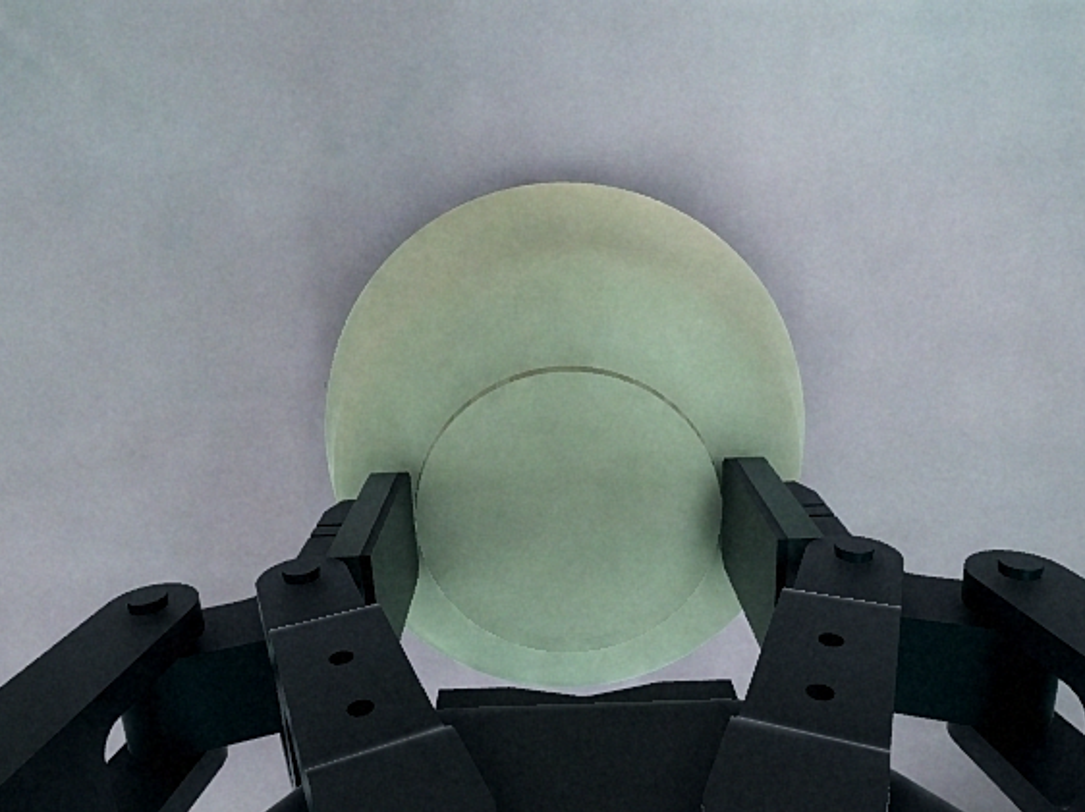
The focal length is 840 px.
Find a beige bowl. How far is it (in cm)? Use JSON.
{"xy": [537, 498], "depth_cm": 15.3}
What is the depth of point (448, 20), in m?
0.196
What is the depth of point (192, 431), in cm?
22.7
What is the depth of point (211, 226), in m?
0.211
